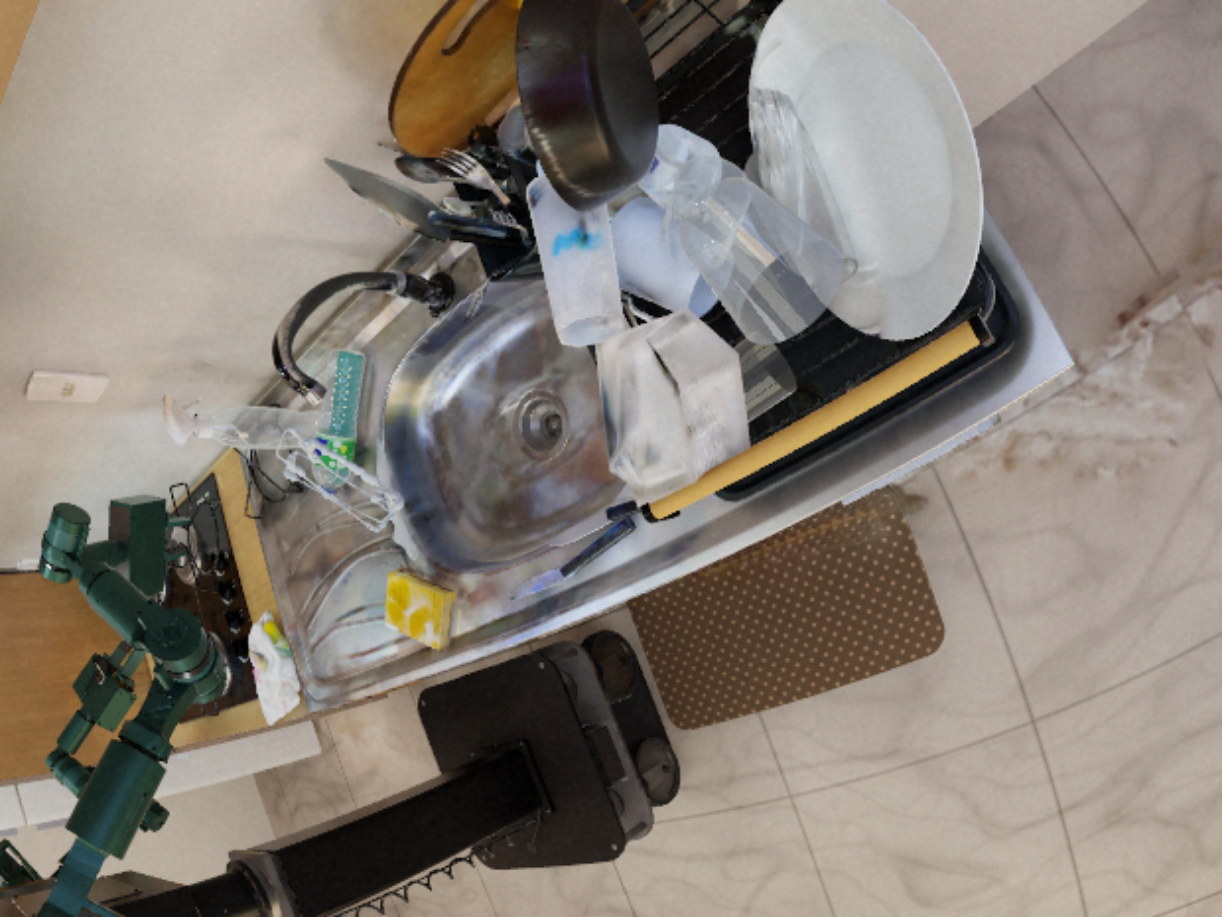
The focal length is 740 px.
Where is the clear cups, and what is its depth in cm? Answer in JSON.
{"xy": [753, 282], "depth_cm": 51.4}
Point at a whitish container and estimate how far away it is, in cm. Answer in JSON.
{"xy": [678, 407], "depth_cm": 52.1}
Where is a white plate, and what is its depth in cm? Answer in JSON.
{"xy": [870, 150], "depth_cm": 47.6}
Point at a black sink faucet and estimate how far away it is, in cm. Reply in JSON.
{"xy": [412, 286], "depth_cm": 88.6}
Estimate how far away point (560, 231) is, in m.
0.58
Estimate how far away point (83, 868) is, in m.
0.50
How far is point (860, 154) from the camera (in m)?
0.49
